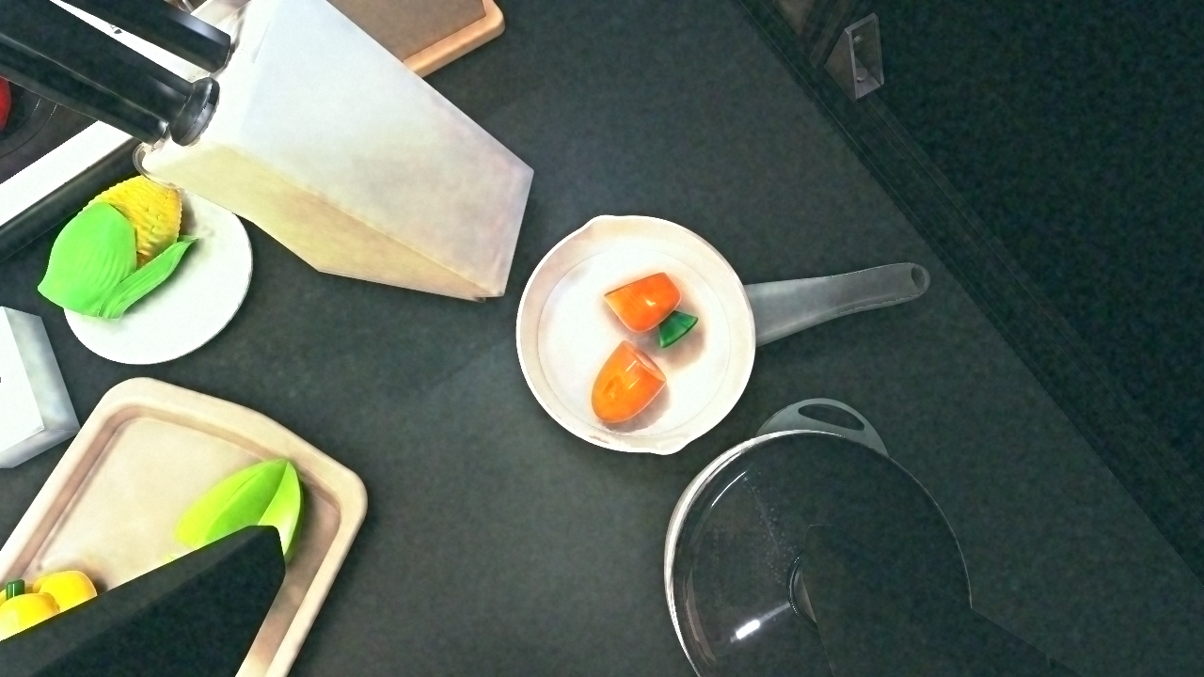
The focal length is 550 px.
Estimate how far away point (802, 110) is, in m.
0.331
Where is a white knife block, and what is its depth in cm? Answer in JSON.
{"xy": [286, 116], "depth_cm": 19.0}
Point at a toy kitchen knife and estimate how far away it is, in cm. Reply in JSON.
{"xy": [177, 28], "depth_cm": 17.2}
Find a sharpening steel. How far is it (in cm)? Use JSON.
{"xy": [70, 34], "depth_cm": 15.1}
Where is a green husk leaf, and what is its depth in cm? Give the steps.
Position in the image: (82, 278)
Edge pixels: (54, 302), (126, 218)
Apparent size = √((126 − 54)² + (302 − 218)²) = 111 px
Real size ≈ 5.4 cm
Depth = focal length × real size / apparent size = 550 × 5.4 / 111 = 26.8 cm
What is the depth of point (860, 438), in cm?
23.8
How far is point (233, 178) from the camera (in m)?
0.200
